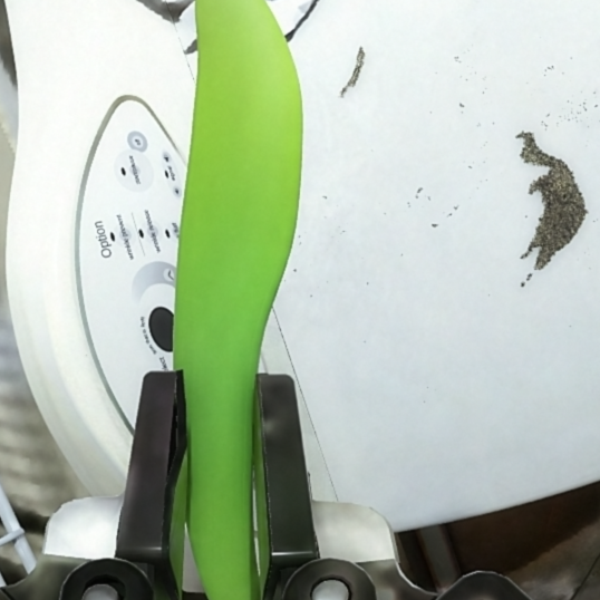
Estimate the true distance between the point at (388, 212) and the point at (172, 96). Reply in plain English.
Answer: 200 millimeters or so.
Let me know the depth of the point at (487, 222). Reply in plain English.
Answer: The point at (487, 222) sits about 383 millimeters away.
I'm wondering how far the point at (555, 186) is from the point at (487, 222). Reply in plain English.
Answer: Just about 58 millimeters.
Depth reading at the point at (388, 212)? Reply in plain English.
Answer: I'd say 404 millimeters.
